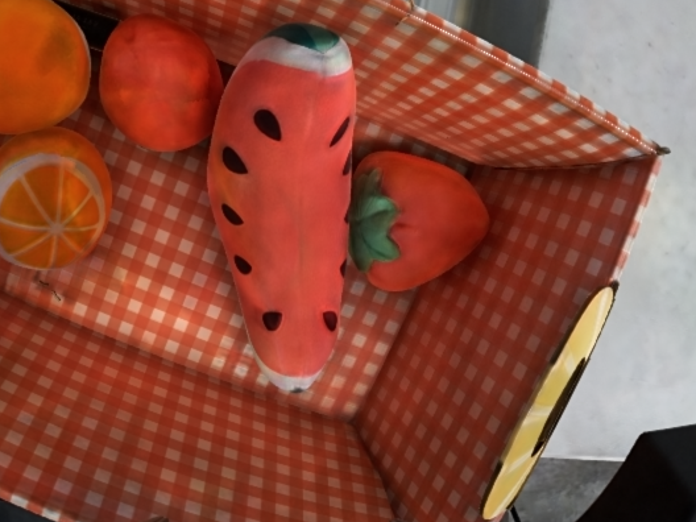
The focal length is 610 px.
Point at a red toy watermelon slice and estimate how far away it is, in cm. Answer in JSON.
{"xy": [272, 169], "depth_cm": 19.3}
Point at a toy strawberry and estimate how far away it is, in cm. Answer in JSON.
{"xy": [409, 247], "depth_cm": 21.7}
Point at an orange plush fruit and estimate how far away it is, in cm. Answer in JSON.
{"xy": [16, 42], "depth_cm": 18.5}
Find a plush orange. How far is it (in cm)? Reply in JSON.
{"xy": [53, 202], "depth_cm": 19.9}
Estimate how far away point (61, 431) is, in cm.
19.2
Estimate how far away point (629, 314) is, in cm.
28.3
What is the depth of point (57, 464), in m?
0.18
